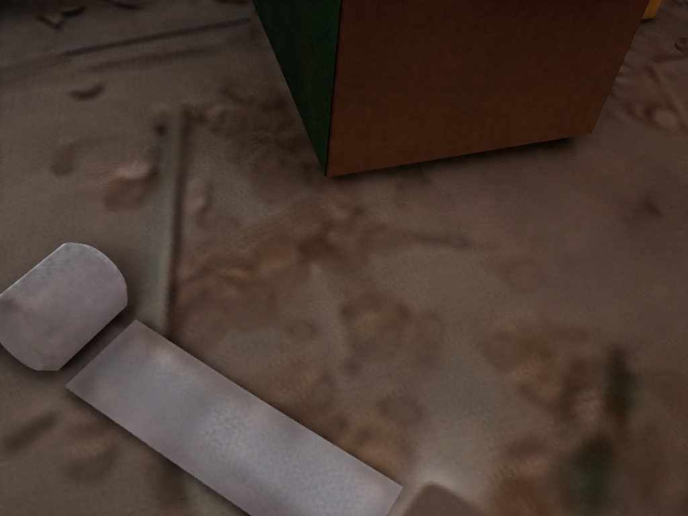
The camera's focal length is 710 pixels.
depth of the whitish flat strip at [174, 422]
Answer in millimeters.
274
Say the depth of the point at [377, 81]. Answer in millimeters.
329
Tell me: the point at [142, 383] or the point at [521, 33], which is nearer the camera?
point at [142, 383]
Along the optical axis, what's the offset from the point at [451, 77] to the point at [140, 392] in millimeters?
-61
